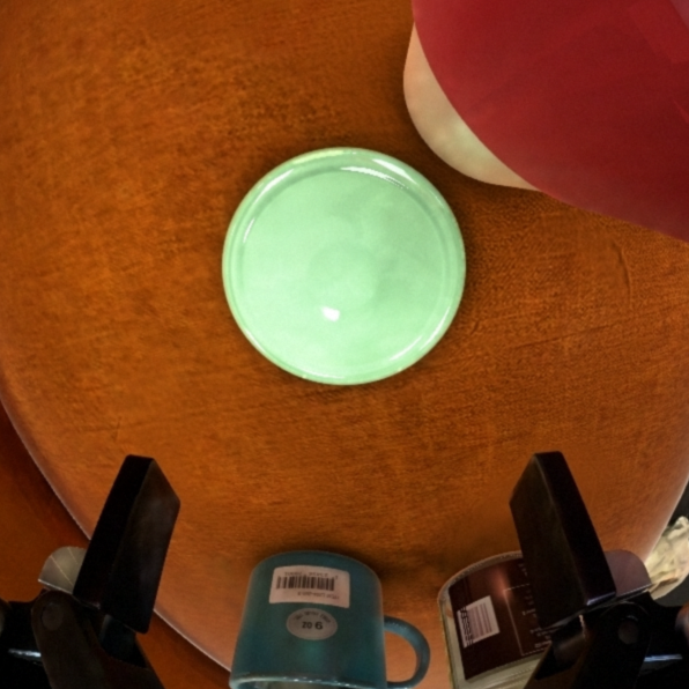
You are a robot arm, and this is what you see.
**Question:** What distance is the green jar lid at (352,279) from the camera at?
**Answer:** Approximately 12.7 cm

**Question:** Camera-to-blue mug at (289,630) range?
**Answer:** Approximately 14.6 cm

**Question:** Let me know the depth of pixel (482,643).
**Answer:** Approximately 15.3 cm

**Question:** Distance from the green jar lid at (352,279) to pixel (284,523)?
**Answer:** Approximately 13.8 cm

